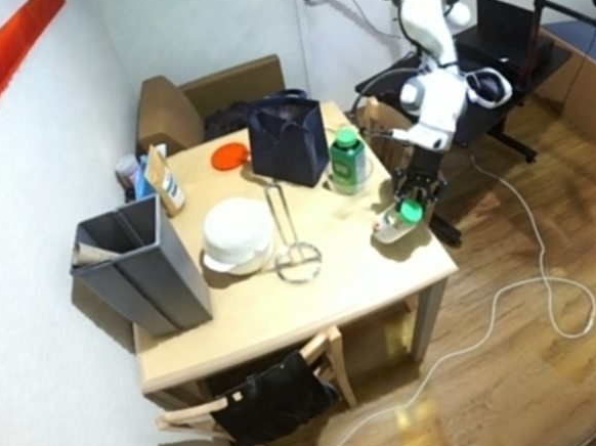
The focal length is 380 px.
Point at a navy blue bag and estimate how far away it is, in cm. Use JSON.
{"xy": [299, 135], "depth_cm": 107.5}
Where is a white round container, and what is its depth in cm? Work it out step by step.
Position in the image: (224, 227)
Edges: (209, 257), (260, 207)
Apparent size = √((260 - 209)² + (257 - 207)²) = 71 px
True size ≈ 19.2 cm
Distance from the camera = focal length × true size / apparent size = 380 × 19.2 / 71 = 102.8 cm
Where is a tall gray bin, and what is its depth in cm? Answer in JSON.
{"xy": [155, 267], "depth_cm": 71.2}
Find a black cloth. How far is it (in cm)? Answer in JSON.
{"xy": [273, 399], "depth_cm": 71.2}
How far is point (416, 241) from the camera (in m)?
1.052
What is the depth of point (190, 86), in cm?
195.1
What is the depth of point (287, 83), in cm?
227.7
